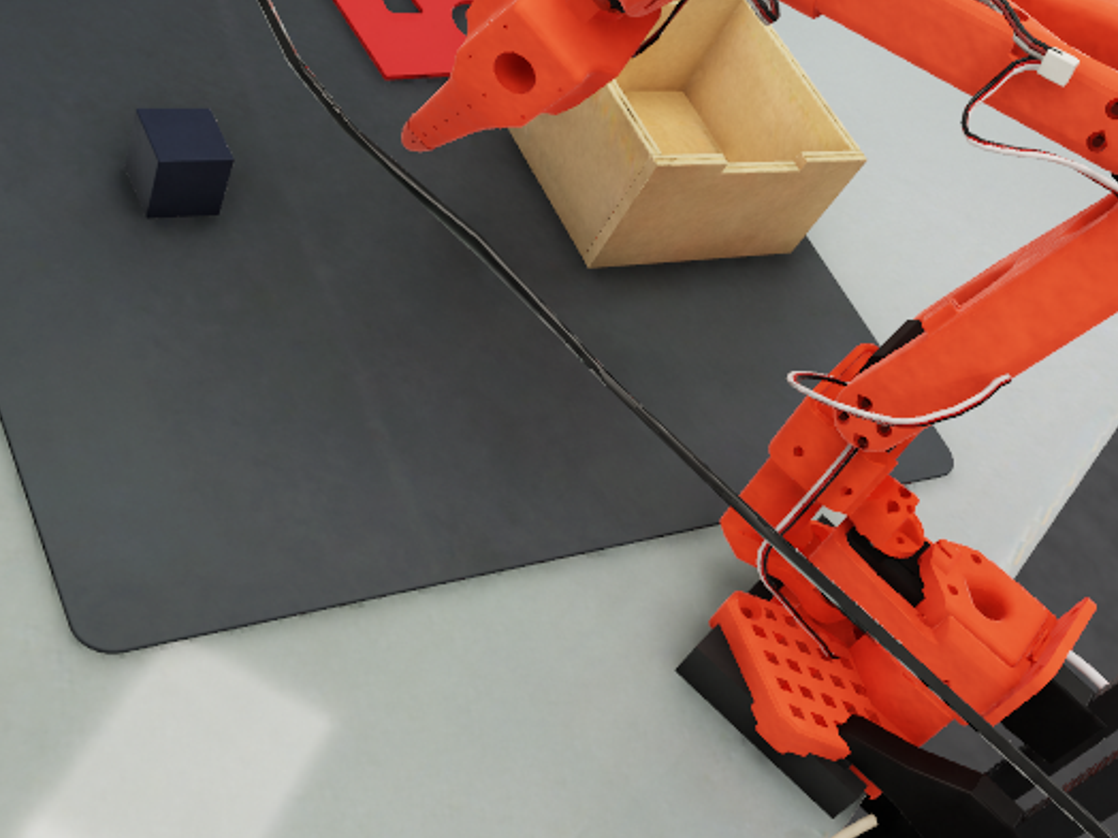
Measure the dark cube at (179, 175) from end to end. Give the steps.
Physical size ≈ 4.1 cm
Endpoints: (179, 109), (179, 216)
Apparent size = 216 - 109 = 107 px
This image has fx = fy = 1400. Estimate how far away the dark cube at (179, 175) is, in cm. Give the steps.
Depth = focal length * physical size / apparent size = 1400 * 4.1 / 107 = 53.6 cm
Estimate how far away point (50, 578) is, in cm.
44.2
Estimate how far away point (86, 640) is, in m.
0.431
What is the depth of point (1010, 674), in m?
0.471
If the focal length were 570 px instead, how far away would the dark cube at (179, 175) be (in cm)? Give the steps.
Depth = focal length * physical size / apparent size = 570 * 4.1 / 107 = 21.8 cm
